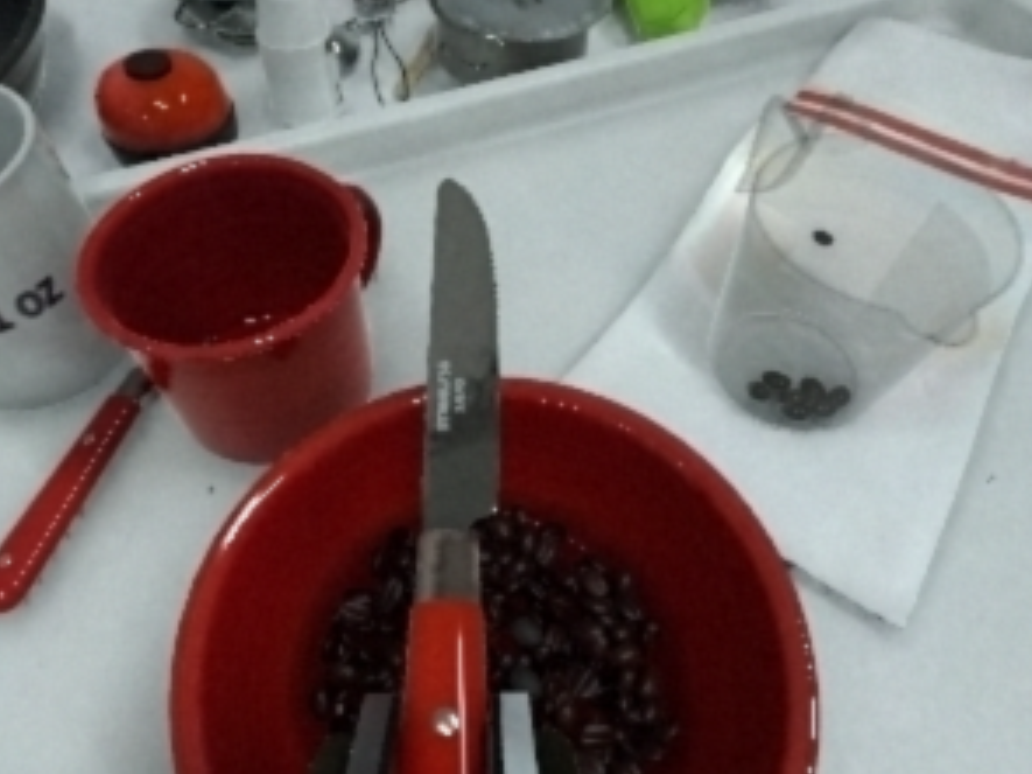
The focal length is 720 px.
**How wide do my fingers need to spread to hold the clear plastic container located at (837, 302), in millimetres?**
72 mm

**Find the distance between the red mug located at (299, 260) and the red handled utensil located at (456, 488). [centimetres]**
17.0 cm

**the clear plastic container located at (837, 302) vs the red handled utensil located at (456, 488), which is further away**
The clear plastic container

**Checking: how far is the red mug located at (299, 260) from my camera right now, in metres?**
0.289 m

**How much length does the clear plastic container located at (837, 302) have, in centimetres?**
10.7 cm

